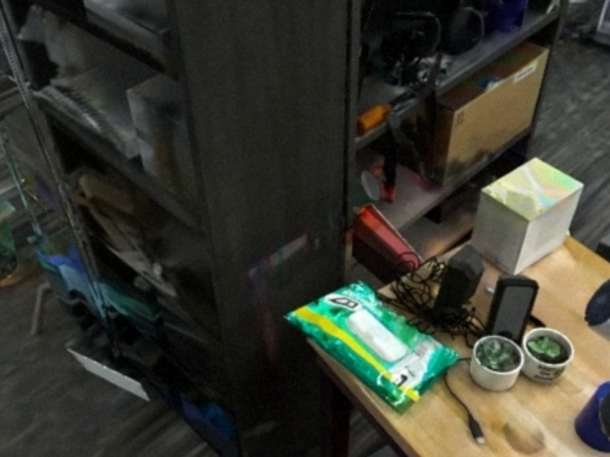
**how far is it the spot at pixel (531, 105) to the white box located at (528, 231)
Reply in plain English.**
0.95 meters or so.

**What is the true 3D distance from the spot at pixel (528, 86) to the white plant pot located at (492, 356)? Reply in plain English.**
My estimate is 1.14 meters.

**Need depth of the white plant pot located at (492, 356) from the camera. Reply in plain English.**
1.17 meters from the camera.

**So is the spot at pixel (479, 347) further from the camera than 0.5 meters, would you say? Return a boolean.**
True

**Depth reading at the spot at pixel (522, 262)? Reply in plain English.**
About 1.36 meters.

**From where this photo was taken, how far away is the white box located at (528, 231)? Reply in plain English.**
It's 1.30 meters away.

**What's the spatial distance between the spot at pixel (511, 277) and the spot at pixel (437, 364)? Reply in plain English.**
Close to 0.20 meters.

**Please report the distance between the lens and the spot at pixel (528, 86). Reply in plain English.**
Depth: 2.05 meters.

